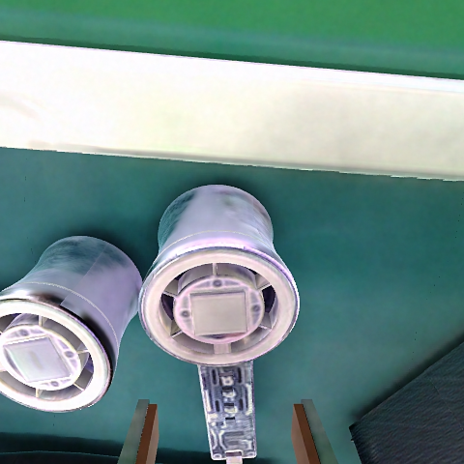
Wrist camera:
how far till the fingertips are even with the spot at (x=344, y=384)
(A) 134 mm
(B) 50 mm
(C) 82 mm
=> C
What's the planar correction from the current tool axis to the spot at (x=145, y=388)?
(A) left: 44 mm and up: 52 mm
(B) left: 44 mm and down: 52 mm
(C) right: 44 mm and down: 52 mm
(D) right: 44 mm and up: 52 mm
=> B
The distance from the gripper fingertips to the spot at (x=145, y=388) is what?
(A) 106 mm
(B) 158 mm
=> A
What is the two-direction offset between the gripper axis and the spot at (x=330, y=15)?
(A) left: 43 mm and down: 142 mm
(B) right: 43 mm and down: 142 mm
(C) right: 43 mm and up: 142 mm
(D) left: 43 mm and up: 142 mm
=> C
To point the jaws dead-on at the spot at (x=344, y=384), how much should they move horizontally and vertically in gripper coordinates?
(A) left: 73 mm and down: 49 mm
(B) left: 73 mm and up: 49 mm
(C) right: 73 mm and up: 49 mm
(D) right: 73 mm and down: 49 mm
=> D
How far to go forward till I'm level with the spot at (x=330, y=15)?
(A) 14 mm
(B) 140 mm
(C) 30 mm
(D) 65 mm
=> D
